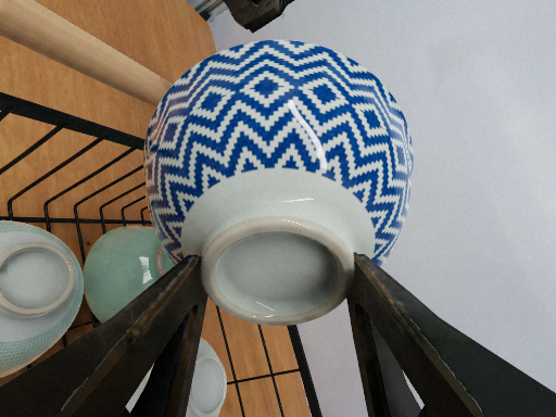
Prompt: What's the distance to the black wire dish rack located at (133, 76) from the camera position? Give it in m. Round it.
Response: 0.16 meters

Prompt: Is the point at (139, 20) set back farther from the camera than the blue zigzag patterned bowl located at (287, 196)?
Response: Yes

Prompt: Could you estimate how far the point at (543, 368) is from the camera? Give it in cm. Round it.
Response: 46 centimeters

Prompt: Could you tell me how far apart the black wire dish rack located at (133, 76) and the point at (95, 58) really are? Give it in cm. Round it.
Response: 2 centimeters

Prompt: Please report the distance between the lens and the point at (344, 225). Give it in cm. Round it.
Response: 9 centimeters

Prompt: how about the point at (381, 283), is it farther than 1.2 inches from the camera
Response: Yes

